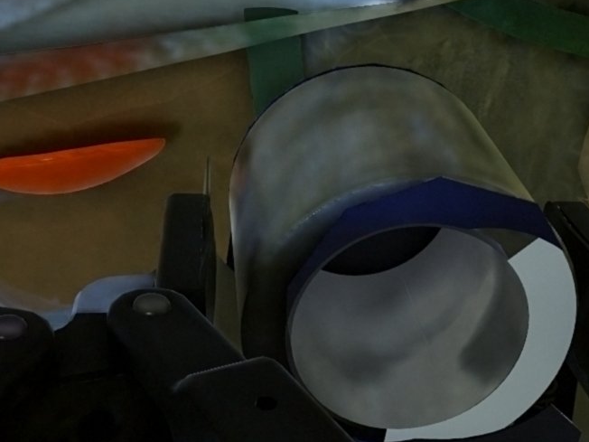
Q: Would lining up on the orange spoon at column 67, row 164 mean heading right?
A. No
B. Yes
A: A
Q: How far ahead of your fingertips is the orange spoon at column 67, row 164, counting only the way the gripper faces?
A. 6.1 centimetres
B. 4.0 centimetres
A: A
